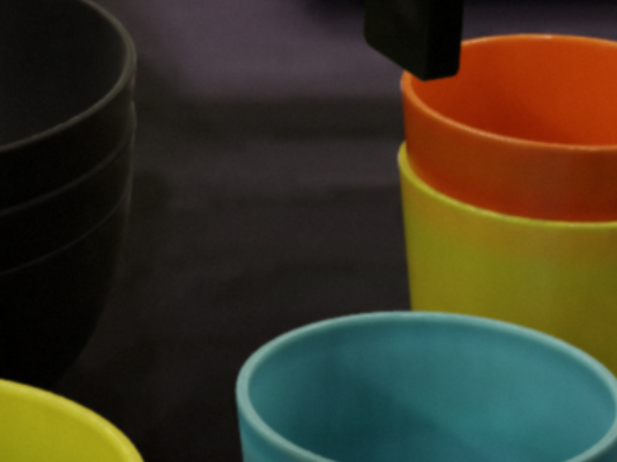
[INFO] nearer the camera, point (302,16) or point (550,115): point (550,115)
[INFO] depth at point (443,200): 26 in
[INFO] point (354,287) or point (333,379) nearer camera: point (333,379)
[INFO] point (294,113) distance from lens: 37 in
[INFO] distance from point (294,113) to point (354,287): 6 in
